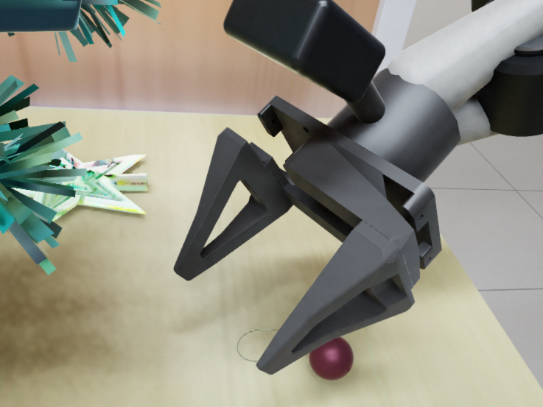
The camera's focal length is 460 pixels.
Query: In terms of distance from the camera, by what margin does the spot at pixel (438,144) exceed the spot at pixel (425,207)?
A) 1.2 centimetres
B) 2.0 centimetres
C) 3.2 centimetres
D) 0.7 centimetres
Result: C
Query: Please report the distance between the lens and the spot at pixel (22,158).
A) 7.7 centimetres
B) 16.6 centimetres
Result: A
Query: Could you estimate how much farther the spot at pixel (312,4) is from the camera than the spot at pixel (69,12)?
A) 12.3 centimetres
B) 6.6 centimetres
C) 22.9 centimetres
D) 3.6 centimetres
Result: D
